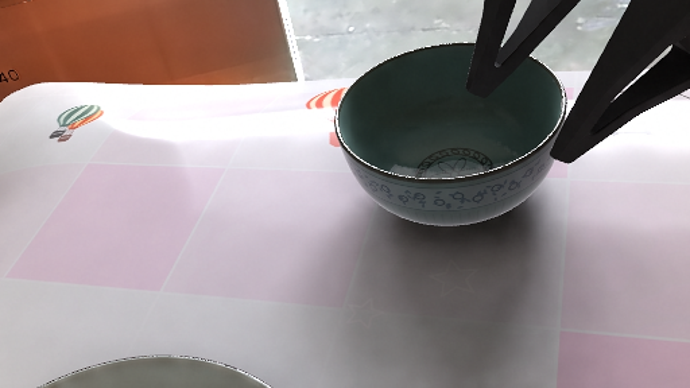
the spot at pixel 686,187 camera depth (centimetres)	37.7
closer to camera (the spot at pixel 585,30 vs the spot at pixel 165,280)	spot at pixel 165,280
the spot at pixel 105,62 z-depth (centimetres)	94.5
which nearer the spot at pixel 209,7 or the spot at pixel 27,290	spot at pixel 27,290
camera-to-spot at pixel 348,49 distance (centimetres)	142.7
